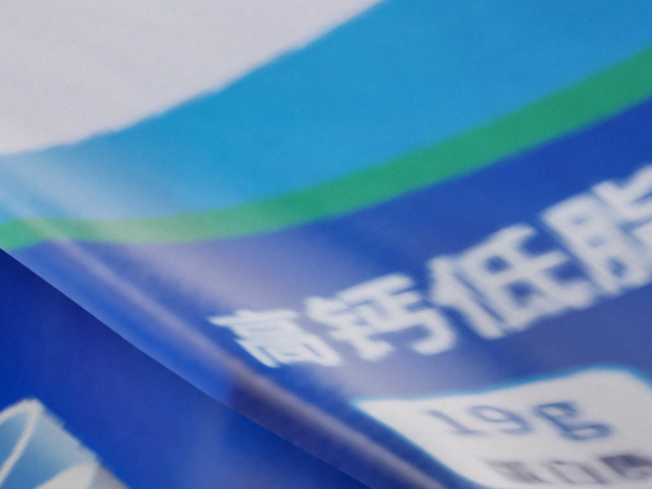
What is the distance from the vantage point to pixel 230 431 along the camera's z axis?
0.327m

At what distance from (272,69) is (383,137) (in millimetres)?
13

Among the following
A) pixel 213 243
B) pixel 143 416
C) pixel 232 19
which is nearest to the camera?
pixel 232 19

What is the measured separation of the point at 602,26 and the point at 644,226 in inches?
1.00

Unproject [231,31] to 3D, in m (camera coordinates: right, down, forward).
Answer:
(-0.009, -0.021, 0.228)

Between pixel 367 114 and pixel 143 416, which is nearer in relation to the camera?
pixel 367 114

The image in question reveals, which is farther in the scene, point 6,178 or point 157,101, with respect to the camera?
point 6,178

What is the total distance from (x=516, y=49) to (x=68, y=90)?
1.83 inches

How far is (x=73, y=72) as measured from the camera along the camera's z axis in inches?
9.26

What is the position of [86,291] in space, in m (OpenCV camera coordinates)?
(-0.028, 0.006, 0.276)

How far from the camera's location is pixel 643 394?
0.849 ft

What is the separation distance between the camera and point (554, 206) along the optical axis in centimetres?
23.8

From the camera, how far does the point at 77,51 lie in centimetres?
23.3

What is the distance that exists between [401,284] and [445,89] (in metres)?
0.030

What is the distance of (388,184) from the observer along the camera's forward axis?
0.238 meters

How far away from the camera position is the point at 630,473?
0.269 meters

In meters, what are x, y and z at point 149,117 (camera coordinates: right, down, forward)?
(-0.018, -0.013, 0.238)

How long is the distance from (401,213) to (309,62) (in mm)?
22

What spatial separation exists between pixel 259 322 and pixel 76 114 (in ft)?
0.129

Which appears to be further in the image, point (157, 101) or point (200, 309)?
point (200, 309)

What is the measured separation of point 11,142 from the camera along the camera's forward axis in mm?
249

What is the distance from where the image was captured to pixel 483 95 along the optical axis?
229 millimetres

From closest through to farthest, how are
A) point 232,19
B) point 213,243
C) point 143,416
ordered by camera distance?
point 232,19 < point 213,243 < point 143,416
